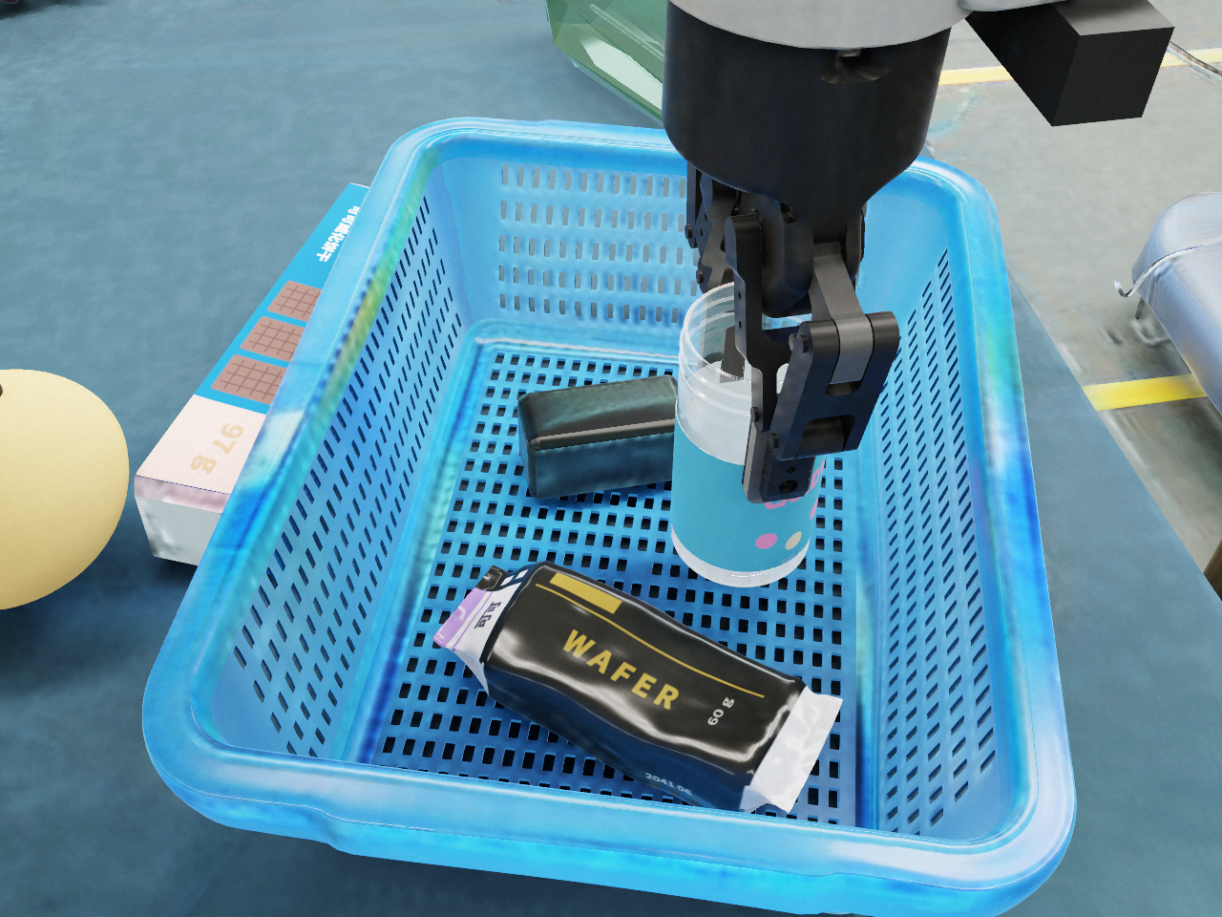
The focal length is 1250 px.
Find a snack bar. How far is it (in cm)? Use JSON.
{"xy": [702, 738], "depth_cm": 41.9}
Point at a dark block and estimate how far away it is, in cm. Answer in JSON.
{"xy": [579, 458], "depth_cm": 52.4}
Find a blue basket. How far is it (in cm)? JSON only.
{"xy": [343, 791], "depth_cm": 33.6}
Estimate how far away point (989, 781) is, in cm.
36.2
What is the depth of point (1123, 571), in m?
0.528
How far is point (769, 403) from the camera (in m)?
0.384
